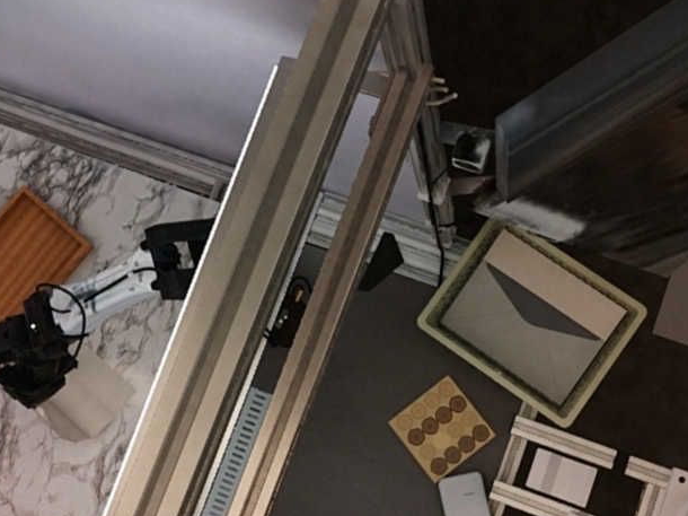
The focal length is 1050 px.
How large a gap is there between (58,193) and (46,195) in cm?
2.0

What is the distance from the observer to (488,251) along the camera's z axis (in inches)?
63.43

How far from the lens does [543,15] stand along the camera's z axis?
8.280 ft

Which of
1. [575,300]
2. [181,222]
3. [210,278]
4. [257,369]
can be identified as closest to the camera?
[210,278]

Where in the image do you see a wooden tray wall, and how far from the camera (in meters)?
(72, 260), 1.735 meters

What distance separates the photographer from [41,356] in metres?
1.399

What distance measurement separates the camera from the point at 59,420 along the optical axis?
1.656 metres

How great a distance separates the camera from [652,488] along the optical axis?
60.98 inches

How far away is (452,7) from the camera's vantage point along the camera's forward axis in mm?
2558

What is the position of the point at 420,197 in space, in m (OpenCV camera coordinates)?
(0.098, -0.078, 1.354)

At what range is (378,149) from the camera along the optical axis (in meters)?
0.914

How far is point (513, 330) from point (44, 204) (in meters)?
0.800

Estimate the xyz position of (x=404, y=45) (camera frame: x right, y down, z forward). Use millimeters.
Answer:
(49, -171, 850)

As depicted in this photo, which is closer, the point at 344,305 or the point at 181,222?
the point at 344,305

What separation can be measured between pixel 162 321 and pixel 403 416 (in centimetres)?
42.1

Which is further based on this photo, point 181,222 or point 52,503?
point 52,503

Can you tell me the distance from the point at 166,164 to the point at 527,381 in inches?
28.15

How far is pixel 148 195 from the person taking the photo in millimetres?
1765
